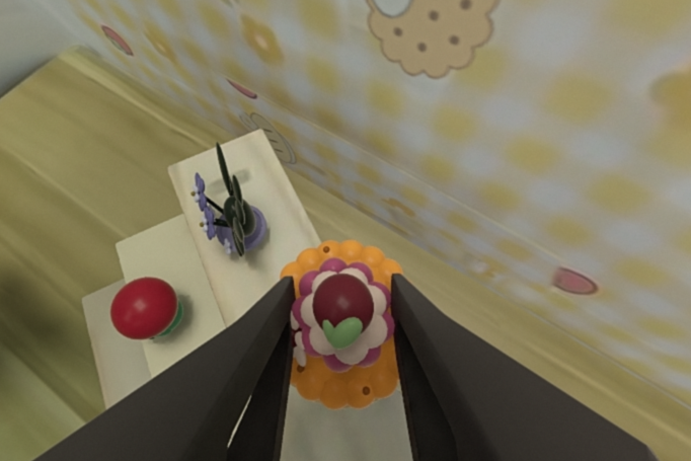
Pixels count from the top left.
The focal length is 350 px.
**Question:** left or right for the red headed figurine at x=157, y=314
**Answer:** I'm going with left.

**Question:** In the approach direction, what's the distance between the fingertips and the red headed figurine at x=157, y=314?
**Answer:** Roughly 5.5 centimetres ahead of the tips.

